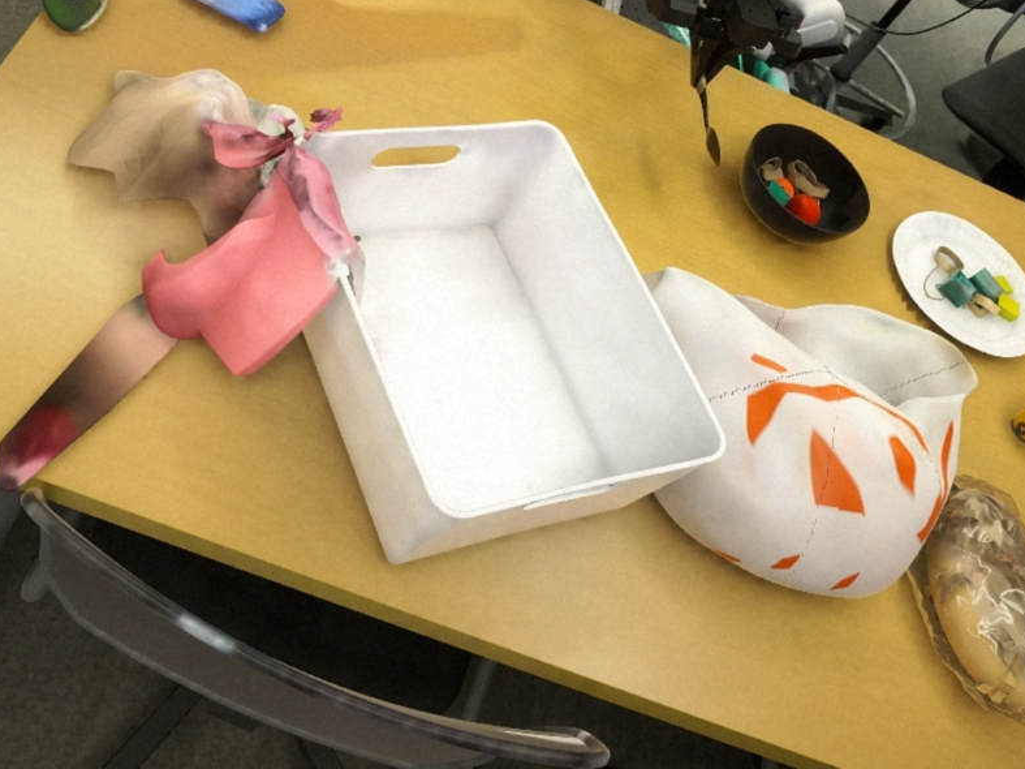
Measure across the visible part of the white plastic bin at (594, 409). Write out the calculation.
Actual size ≈ 38.3 cm
Opposite edges: (419, 127), (564, 521)
Apparent size = sqrt((564 - 419)^2 + (521 - 127)^2) = 420 px
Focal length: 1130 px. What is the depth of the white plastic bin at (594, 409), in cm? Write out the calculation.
Distance from the camera = focal length * actual size / apparent size = 1130 * 38.3 / 420 = 103.0 cm
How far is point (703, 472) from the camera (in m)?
1.031
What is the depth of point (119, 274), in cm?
102.6
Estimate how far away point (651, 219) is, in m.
1.337
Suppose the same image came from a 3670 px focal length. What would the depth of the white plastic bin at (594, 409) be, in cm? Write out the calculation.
Distance from the camera = focal length * actual size / apparent size = 3670 * 38.3 / 420 = 334.7 cm
